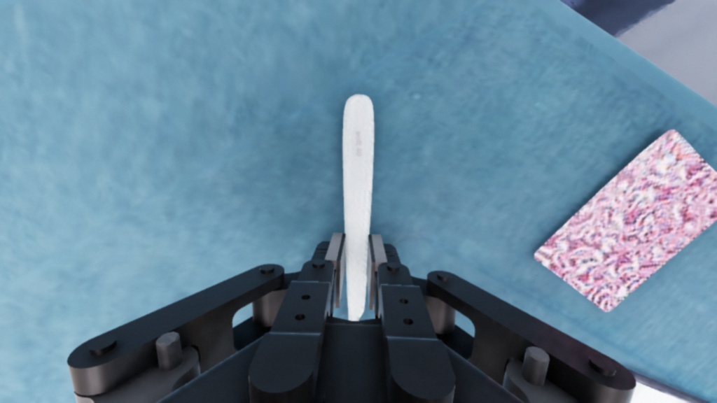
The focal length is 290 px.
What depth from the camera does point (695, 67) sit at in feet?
0.891

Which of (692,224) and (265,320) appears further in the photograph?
(692,224)

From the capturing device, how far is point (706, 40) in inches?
9.81

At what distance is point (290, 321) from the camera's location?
0.234 ft

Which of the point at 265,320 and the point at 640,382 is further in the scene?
the point at 640,382

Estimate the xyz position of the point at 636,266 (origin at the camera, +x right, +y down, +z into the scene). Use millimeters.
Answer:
(150, 35, 158)

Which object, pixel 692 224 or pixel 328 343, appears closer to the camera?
pixel 328 343

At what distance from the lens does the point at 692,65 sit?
271 millimetres

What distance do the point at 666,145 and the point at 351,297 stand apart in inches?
6.78

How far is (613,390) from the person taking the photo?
62 mm

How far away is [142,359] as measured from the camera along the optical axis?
0.069m

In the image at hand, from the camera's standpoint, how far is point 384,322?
0.074 m

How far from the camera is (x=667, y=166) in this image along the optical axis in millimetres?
145

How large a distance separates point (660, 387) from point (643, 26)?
0.293m

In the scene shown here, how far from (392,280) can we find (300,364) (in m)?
0.053

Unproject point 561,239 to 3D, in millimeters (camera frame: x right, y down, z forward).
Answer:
(107, 20, 154)

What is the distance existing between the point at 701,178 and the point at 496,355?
0.157 meters
